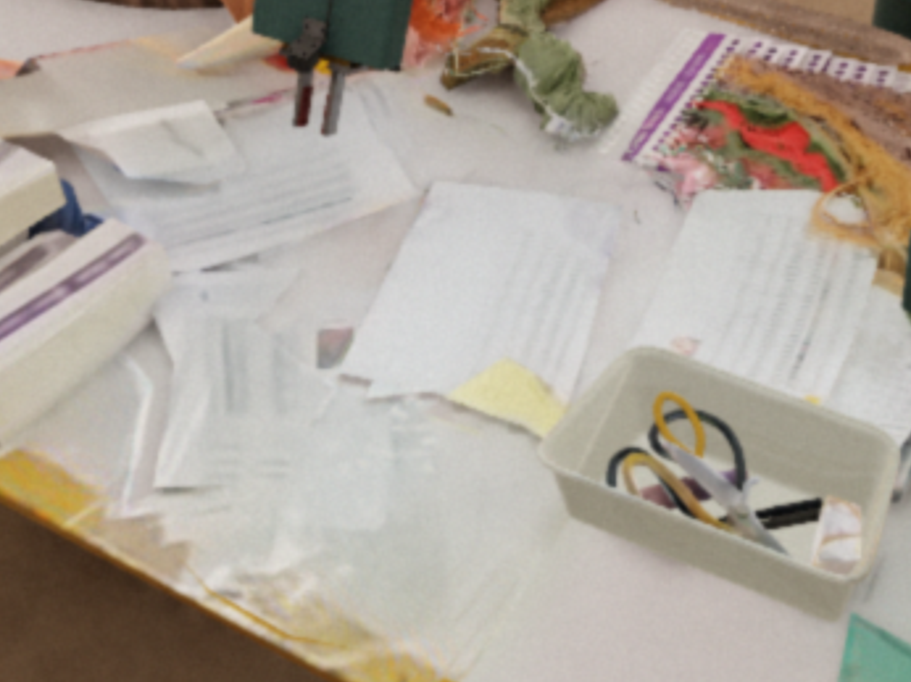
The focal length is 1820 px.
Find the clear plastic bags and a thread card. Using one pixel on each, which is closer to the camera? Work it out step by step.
Clear plastic bags: at (396, 522), depth ≈ 165.8 cm
Thread card: at (649, 132), depth ≈ 199.3 cm
Compare the depths: 165.8 < 199.3
Closer: clear plastic bags
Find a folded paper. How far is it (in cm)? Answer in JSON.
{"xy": [180, 130], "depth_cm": 201.4}
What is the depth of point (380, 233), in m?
1.919
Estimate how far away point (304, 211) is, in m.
1.946
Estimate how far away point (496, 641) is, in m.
1.567
